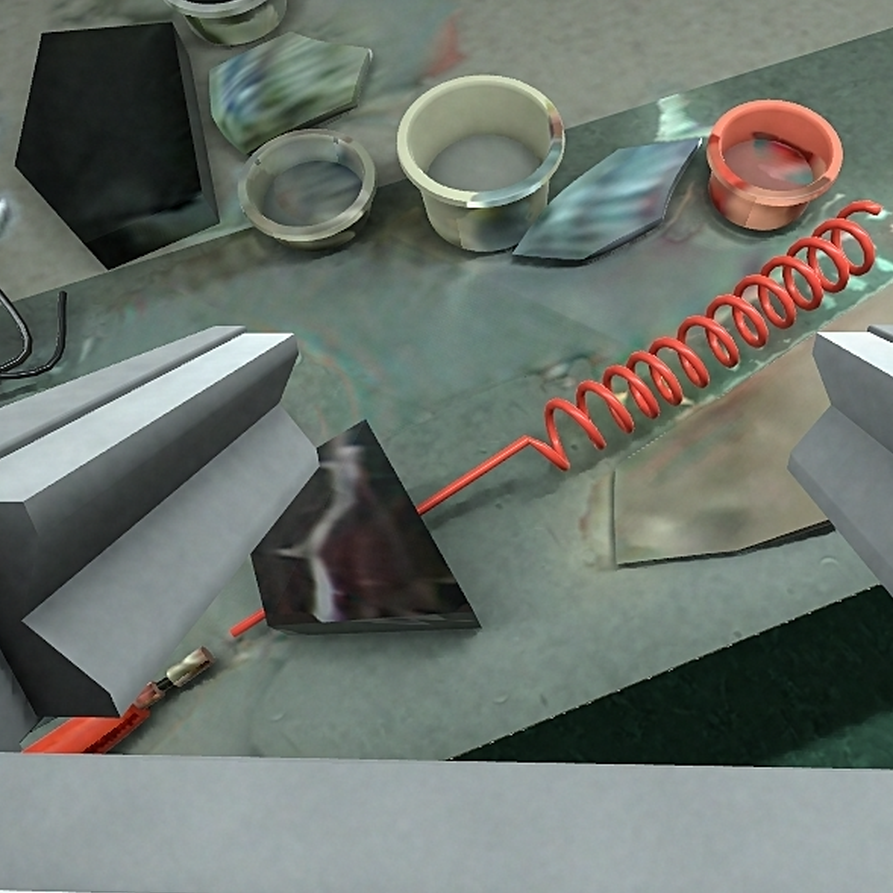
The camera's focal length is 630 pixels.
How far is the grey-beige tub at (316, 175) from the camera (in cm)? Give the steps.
Physical size ≈ 14.9 cm
Edge pixels: (244, 166), (369, 208)
Apparent size = √((369 - 244)² + (208 - 166)²) = 132 px
Depth = focal length · physical size / apparent size = 630 · 14.9 / 132 = 71.1 cm
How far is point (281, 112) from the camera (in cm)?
72.8
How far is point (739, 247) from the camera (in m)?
0.693
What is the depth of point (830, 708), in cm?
126.9
